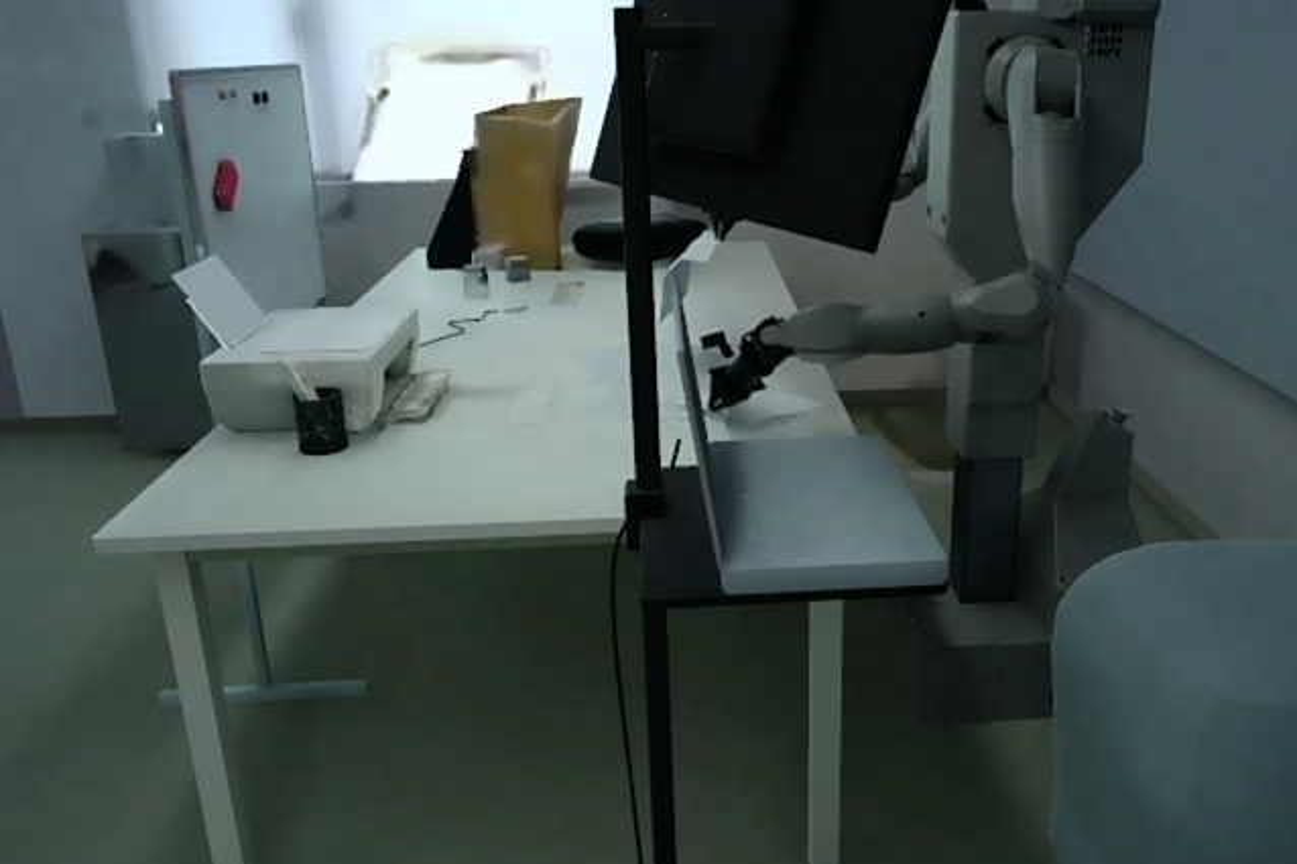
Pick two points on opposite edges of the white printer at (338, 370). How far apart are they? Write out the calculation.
True size ≈ 50.2 cm
Endpoints: (199, 367), (449, 374)
Apparent size = √((449 − 199)² + (374 − 367)²) = 250 px
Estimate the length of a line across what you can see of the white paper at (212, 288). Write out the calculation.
True size ≈ 15.3 cm
Endpoints: (193, 264), (247, 331)
Apparent size = √((247 − 193)² + (331 − 264)²) = 86 px
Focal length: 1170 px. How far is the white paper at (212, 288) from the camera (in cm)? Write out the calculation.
Distance = focal length × true size / apparent size = 1170 × 15.3 / 86 = 208.2 cm
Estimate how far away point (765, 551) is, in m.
1.28
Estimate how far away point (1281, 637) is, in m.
1.59
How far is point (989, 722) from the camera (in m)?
2.48
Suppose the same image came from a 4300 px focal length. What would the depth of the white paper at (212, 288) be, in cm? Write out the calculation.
Distance = focal length × true size / apparent size = 4300 × 15.3 / 86 = 765.0 cm
